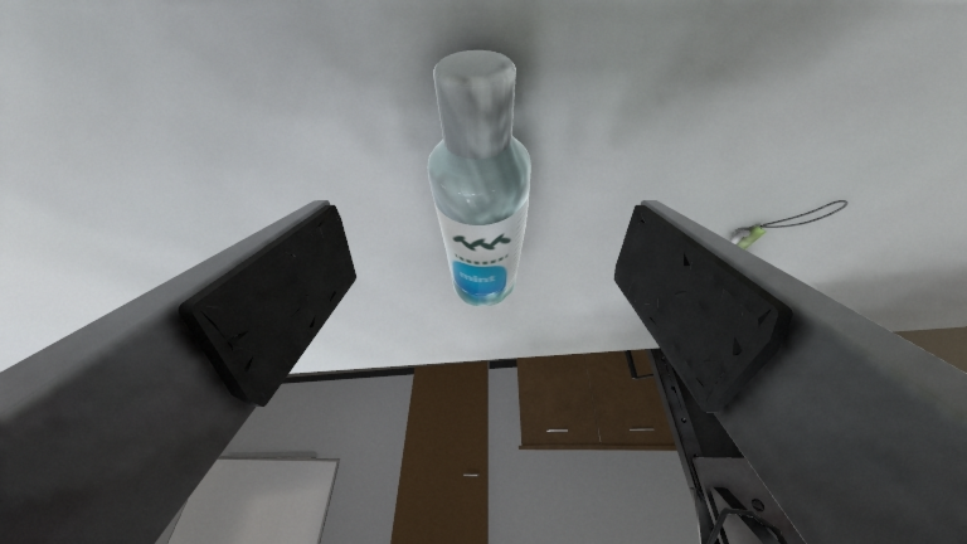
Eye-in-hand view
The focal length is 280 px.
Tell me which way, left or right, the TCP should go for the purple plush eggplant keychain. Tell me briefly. Right, as far as I can tell.
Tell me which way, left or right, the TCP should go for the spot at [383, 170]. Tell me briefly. Left, as far as I can tell.
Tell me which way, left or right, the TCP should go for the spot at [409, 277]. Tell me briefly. Left, as far as I can tell.
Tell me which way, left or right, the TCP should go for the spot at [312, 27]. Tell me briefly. Left, as far as I can tell.
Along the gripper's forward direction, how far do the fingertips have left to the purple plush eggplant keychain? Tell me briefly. Around 83 mm to go.
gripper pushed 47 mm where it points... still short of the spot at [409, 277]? yes
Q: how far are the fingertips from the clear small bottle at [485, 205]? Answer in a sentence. The fingertips are 27 mm from the clear small bottle at [485, 205].
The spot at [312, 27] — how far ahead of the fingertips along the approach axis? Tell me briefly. Approx. 46 mm.
